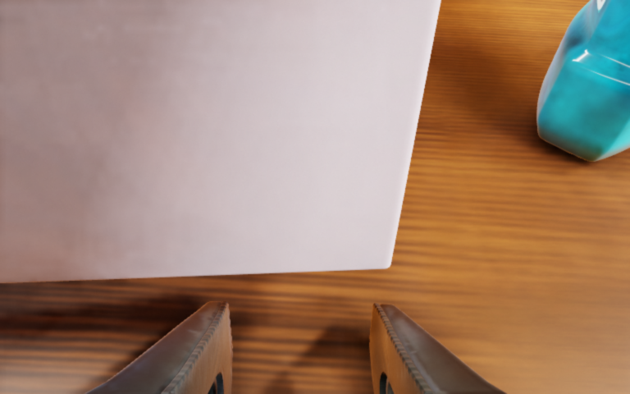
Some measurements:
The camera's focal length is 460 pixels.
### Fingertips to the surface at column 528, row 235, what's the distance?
0.063 m

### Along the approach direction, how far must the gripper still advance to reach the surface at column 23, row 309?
0.009 m

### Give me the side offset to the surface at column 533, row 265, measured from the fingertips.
Right by 0.053 m

